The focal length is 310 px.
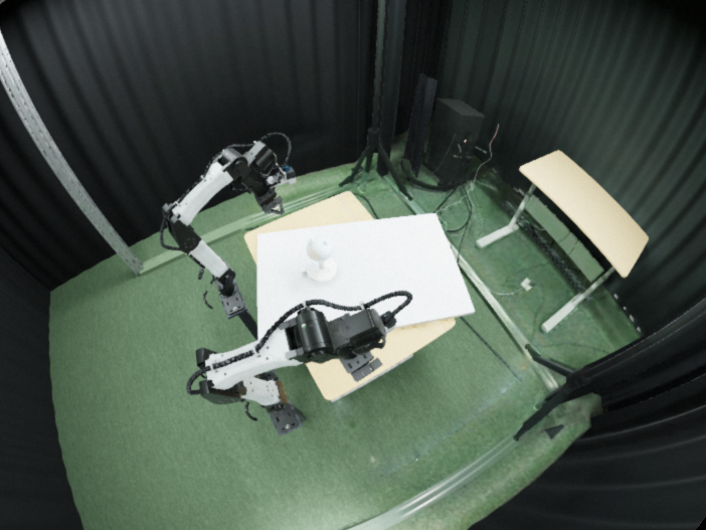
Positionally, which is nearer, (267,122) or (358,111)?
(267,122)

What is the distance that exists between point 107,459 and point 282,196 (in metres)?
2.169

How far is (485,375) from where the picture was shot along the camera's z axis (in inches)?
60.14

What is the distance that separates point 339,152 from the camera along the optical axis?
7.592 ft

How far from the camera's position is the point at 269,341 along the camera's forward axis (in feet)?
1.602

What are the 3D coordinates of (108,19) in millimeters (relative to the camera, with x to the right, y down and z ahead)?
(-1186, -1199, 810)

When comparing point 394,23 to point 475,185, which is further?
point 475,185

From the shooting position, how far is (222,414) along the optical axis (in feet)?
4.518

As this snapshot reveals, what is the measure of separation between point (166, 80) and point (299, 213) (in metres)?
1.115

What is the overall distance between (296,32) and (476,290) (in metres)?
1.906

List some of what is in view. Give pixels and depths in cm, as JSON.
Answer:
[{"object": "white desk lamp", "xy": [317, 267], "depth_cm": 116.2}]

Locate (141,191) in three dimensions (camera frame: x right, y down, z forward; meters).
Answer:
(-1.422, -0.489, 1.695)

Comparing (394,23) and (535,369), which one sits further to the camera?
(535,369)

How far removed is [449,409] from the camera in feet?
4.695

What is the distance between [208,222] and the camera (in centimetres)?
207.7

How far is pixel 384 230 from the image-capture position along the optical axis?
130.1 cm

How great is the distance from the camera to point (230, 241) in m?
1.984

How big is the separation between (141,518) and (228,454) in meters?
0.720
